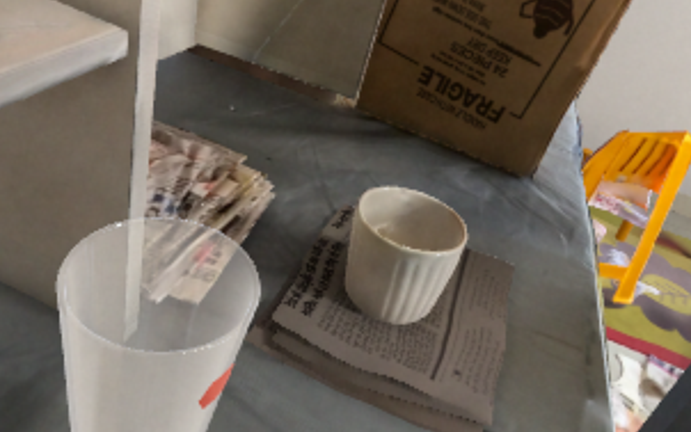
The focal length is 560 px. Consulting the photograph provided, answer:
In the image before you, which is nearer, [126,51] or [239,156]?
[126,51]

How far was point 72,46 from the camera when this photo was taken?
0.624ft

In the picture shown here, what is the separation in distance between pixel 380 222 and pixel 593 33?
32.4 centimetres

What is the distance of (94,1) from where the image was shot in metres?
0.22

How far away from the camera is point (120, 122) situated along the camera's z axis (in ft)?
0.80

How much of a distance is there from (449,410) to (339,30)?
0.43 metres

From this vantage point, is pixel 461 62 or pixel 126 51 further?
pixel 461 62

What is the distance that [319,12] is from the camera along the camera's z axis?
607 mm

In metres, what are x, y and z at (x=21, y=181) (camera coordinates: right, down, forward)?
(-0.167, -0.018, 0.288)

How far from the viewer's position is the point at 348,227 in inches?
18.30

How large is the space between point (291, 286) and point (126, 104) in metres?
0.19

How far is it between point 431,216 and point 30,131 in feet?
0.84

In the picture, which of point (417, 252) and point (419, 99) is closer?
point (417, 252)

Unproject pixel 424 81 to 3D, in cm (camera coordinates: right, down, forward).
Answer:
(9.0, -15.5, 62.7)

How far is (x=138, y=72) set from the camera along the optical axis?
228 mm

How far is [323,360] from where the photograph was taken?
0.34 m

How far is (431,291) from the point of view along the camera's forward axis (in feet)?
1.21
